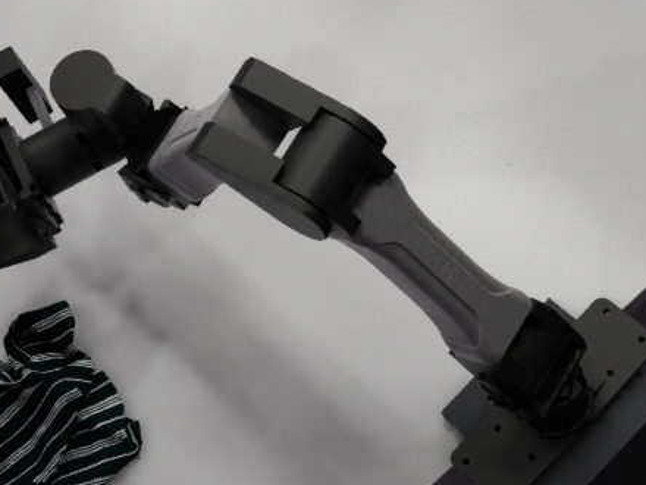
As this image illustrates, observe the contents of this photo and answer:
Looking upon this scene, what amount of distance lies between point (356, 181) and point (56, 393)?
18.50 inches

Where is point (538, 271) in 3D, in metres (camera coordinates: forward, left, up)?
(2.054, -0.192, -0.026)

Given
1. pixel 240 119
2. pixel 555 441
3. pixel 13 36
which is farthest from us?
pixel 13 36

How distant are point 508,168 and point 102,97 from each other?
411 mm

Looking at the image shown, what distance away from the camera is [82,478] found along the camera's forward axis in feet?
6.74

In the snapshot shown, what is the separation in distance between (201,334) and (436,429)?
0.24 metres

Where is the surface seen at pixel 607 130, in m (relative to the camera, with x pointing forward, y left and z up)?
(2.093, -0.258, 0.102)

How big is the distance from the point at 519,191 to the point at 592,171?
68 mm

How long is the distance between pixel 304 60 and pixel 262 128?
43.3cm

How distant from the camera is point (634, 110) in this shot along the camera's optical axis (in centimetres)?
209.4

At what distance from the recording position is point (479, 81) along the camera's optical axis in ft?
7.02

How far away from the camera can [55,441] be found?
6.766 feet

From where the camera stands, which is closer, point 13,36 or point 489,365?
point 489,365

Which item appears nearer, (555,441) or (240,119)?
(240,119)

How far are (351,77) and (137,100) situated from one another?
313 millimetres

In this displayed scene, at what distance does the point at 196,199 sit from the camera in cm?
191.2

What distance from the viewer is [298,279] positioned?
2100mm

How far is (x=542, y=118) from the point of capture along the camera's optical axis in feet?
6.93

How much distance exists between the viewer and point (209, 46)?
2.21m

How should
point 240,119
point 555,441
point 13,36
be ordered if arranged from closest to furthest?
point 240,119, point 555,441, point 13,36

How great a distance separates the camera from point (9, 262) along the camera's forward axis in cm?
200.4

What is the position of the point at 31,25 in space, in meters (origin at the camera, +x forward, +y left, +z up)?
(2.268, 0.292, 0.217)
